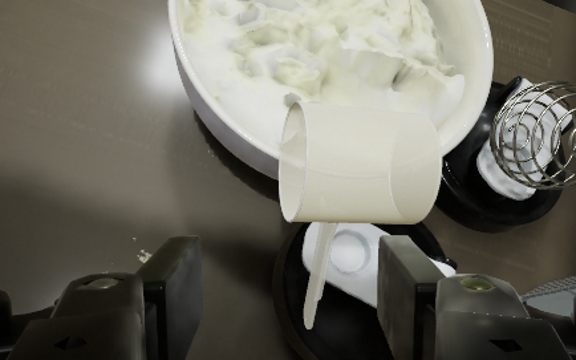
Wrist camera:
Now determine: the spot at pixel [153, 270] or the translucent scoop seen at [335, 180], which is farther from the camera? Return JSON.
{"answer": "translucent scoop seen at [335, 180]"}
the depth at the spot at pixel [69, 77] in inches? Return JSON.
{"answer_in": 10.5}
Is the spot at pixel [31, 170] or is the spot at pixel [461, 239] the farther one from the camera? Return JSON.
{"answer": "spot at pixel [461, 239]"}
What's the depth to the spot at pixel [279, 222] in inches? Return JSON.
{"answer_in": 10.6}
Estimate the real-world distance between the translucent scoop seen at [335, 180] and the spot at pixel [279, 222]. I need it in inches. Return JSON.
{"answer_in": 4.3}
